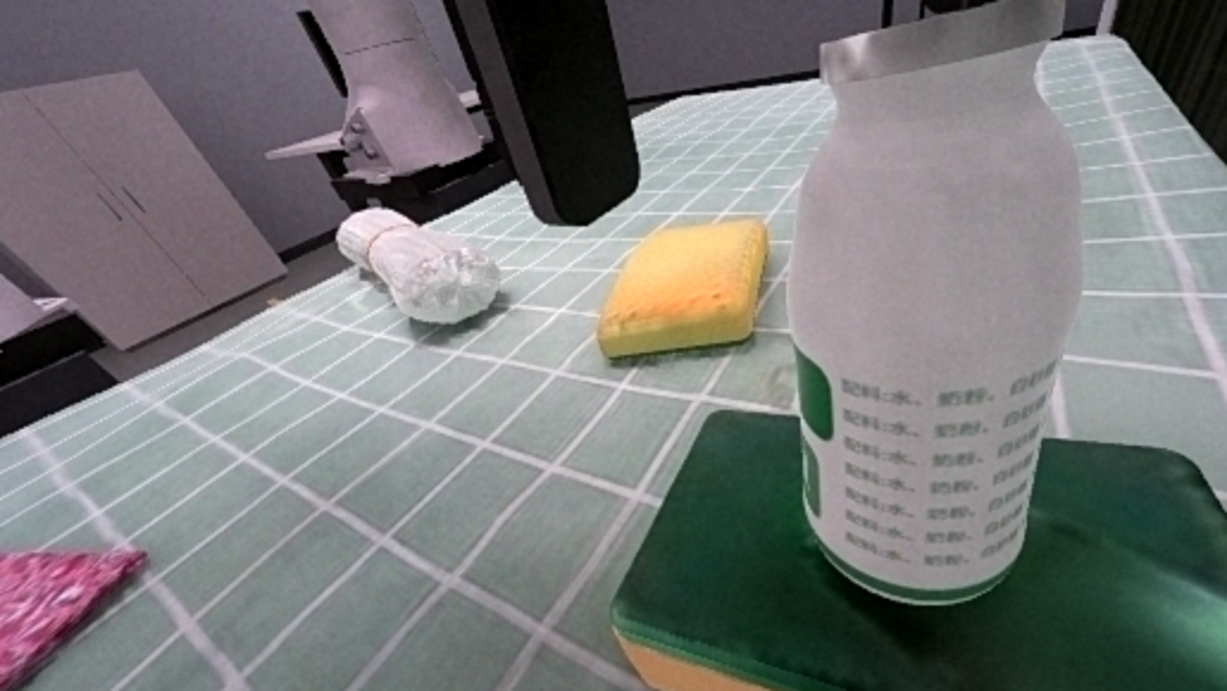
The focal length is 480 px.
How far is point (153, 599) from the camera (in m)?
0.163
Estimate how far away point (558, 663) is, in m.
0.118
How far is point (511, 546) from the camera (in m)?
0.148
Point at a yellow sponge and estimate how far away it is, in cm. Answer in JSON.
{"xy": [649, 310], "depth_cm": 20.6}
